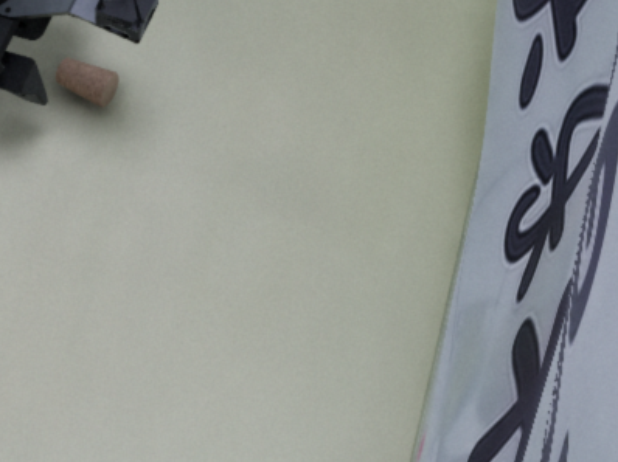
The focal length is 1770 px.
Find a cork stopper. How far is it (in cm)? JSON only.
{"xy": [73, 76], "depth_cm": 105.3}
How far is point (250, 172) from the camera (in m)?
1.04
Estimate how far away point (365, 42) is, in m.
1.08
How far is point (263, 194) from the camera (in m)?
1.03
